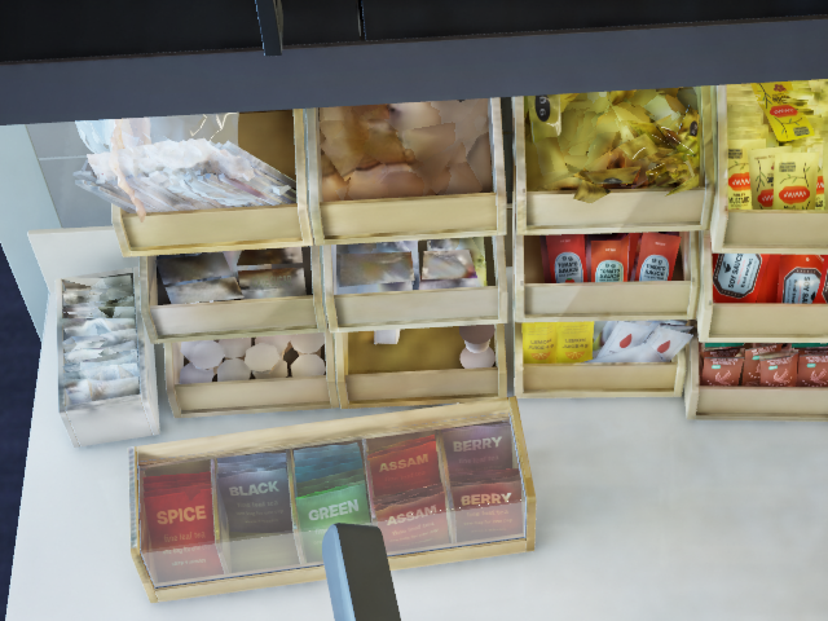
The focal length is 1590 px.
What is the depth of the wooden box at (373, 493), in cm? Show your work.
Physical size ≈ 35.9 cm
Opposite edges: (129, 526), (531, 472)
Size in the image = sqrt((531 - 129)^2 + (526 - 472)^2) = 406 px
Distance = focal length * physical size / size in the image = 1590 * 35.9 / 406 = 140.6 cm
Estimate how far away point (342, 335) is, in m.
1.543
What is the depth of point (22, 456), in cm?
258.1
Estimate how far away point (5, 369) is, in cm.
268.5
